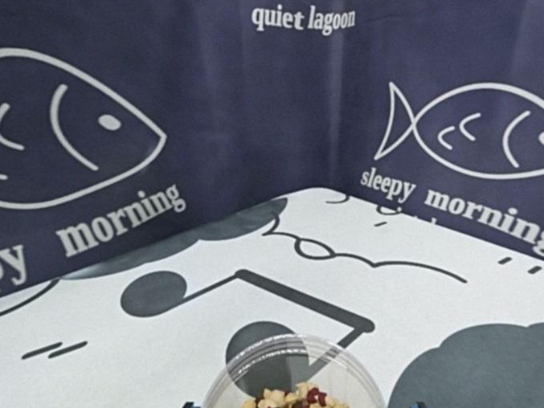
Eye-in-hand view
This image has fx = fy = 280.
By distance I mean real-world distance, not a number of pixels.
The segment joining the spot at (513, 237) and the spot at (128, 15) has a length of 0.49 meters.
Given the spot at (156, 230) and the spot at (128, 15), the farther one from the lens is the spot at (156, 230).
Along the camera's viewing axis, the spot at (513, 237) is 0.32 meters out.
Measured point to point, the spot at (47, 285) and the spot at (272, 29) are 0.42 meters apart.
